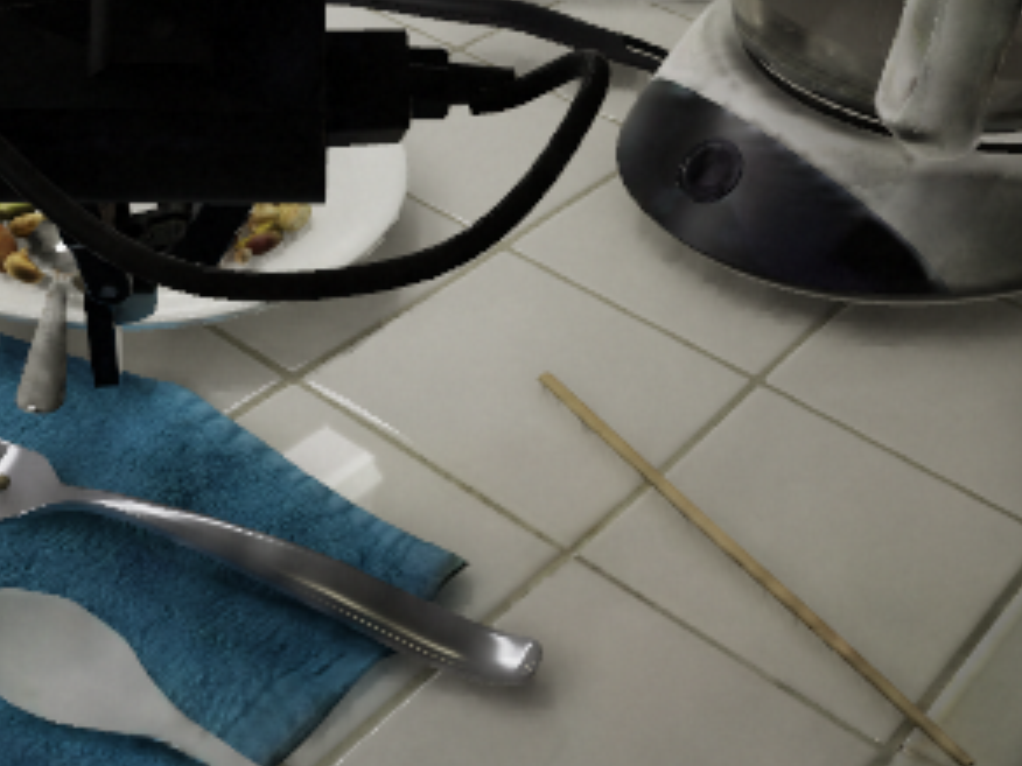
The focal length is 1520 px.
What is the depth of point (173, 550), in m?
0.42
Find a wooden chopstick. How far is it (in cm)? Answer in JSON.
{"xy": [852, 659], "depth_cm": 41.5}
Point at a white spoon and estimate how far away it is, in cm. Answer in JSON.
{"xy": [57, 683], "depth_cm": 38.5}
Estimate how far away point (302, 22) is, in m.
0.25
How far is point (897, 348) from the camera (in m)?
0.54
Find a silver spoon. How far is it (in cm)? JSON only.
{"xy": [40, 389], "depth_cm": 43.3}
